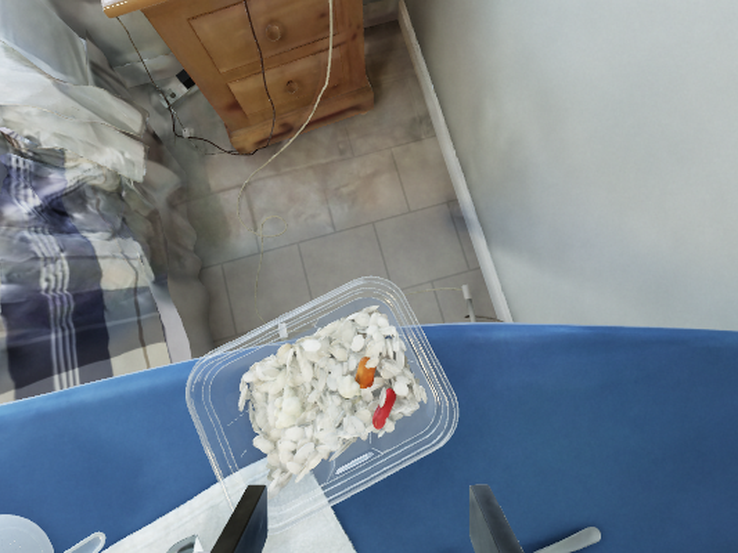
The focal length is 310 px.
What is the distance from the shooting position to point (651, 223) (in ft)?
1.636

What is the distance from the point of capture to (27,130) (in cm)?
67.2

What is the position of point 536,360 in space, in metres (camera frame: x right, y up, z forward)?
(0.163, -0.081, 0.297)

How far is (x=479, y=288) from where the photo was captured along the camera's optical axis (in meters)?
1.218

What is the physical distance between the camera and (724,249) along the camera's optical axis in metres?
0.408

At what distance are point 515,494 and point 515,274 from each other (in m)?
0.809

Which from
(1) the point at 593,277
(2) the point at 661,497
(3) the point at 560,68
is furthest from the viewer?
(1) the point at 593,277

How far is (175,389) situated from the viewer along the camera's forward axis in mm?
304

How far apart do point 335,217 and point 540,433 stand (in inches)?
43.24

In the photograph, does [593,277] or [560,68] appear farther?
[593,277]

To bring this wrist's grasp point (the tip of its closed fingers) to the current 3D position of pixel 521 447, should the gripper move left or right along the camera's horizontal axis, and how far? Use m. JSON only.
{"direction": "right", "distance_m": 0.144}

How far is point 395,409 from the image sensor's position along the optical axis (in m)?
0.253

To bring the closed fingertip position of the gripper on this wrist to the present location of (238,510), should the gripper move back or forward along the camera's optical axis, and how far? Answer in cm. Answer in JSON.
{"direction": "back", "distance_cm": 2.5}

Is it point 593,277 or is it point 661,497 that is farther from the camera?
point 593,277

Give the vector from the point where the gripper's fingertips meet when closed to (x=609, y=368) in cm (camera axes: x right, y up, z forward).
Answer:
(23.2, 0.2, 16.4)

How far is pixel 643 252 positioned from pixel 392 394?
54.5 centimetres

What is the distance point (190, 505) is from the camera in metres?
0.287

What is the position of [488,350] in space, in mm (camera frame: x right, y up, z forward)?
(117, -72, 300)

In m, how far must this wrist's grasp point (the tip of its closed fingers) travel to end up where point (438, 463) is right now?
0.191

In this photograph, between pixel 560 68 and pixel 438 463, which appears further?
pixel 560 68

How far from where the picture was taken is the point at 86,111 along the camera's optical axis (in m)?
0.756

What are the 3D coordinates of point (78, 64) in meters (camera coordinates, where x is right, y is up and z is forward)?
(-0.836, 0.612, 0.900)

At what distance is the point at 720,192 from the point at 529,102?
0.435 metres

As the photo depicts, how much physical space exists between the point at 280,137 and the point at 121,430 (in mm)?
1214

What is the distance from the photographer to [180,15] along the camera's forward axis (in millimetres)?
764

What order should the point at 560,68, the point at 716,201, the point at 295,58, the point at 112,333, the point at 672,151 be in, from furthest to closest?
1. the point at 295,58
2. the point at 112,333
3. the point at 560,68
4. the point at 672,151
5. the point at 716,201

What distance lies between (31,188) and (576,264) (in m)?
1.203
